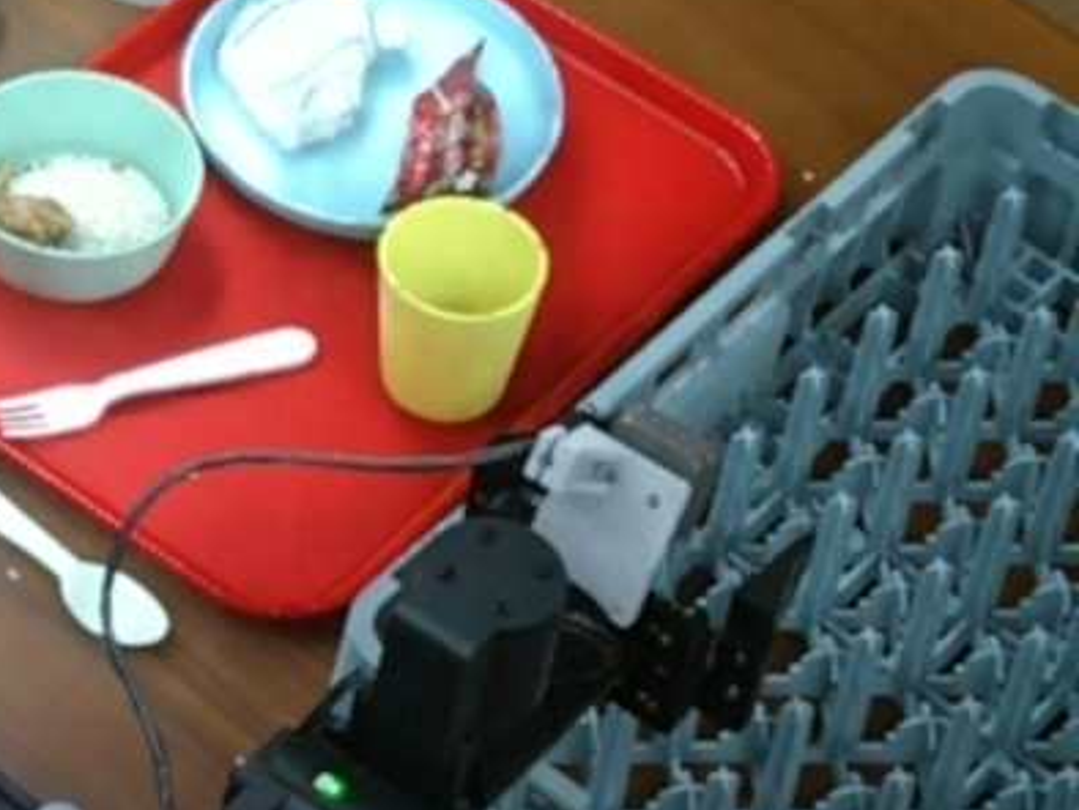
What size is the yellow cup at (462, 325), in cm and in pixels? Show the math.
Physical size ≈ 10.3 cm
Opposite edges: (462, 197), (462, 420)
Apparent size = 420 - 197 = 223 px
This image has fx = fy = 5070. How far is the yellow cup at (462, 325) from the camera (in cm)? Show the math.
Depth = focal length · physical size / apparent size = 5070 · 10.3 / 223 = 234.2 cm
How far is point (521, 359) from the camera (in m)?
2.376
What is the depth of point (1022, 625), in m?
2.276
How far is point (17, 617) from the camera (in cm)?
224.8
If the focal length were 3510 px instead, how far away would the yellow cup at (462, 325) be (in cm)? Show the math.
Depth = focal length · physical size / apparent size = 3510 · 10.3 / 223 = 162.1 cm
